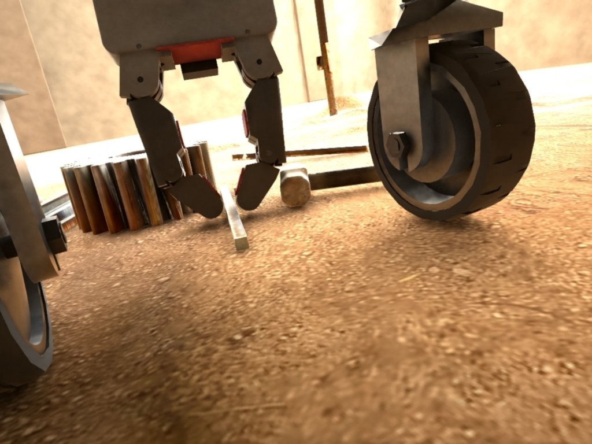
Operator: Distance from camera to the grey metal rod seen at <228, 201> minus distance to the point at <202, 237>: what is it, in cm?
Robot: 7.8 centimetres
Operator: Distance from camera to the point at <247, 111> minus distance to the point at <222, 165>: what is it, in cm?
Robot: -41.9 centimetres
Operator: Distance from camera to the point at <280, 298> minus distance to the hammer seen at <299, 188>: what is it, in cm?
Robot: -18.7 centimetres
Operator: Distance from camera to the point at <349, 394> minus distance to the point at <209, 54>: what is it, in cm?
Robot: -28.5 centimetres
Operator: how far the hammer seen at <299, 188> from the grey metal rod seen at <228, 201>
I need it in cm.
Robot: 9.4 centimetres
